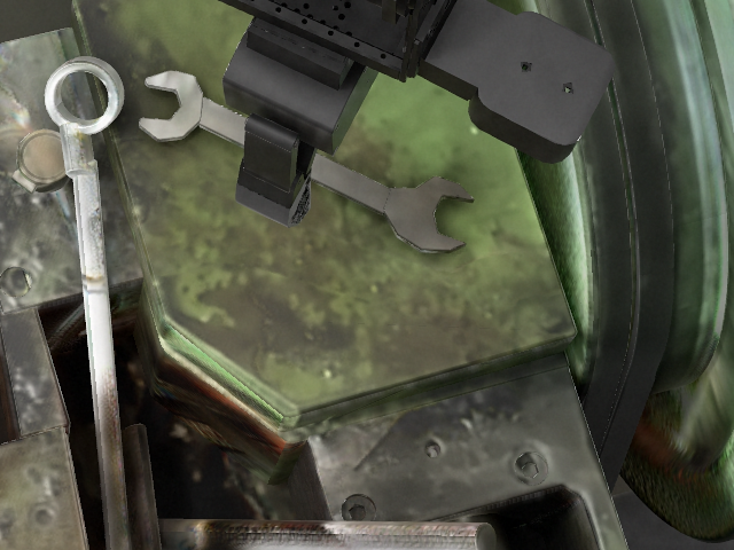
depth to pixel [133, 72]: 1.4 m
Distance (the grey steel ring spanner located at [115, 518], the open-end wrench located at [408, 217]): 0.2 m
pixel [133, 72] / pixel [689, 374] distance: 0.3 m
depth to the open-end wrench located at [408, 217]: 1.4 m
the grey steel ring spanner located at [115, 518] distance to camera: 1.4 m
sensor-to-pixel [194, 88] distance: 1.4 m
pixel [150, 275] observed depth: 1.4 m
